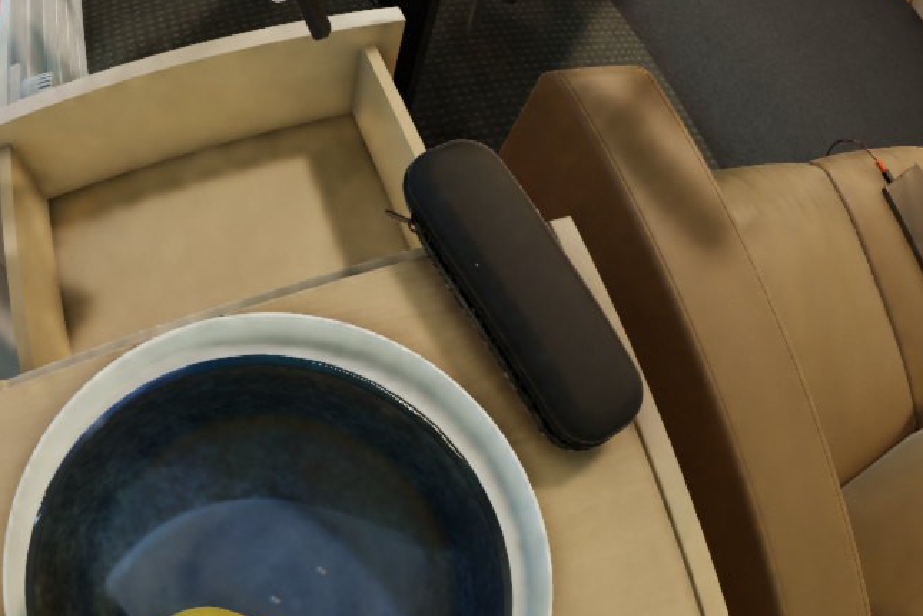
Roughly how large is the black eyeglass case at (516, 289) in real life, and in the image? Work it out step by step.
True size ≈ 17.6 cm
Edge pixels: (420, 154), (618, 432)
Size in pixels = sqrt((618 - 420)^2 + (432 - 154)^2) = 341 px
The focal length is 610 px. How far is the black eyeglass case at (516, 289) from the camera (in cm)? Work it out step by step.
Depth = focal length * true size / size in pixels = 610 * 17.6 / 341 = 31.5 cm
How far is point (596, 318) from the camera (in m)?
0.29
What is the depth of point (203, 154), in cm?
52.7
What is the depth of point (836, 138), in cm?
149.9
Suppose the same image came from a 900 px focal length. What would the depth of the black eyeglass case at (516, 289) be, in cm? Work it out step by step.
Depth = focal length * true size / size in pixels = 900 * 17.6 / 341 = 46.5 cm
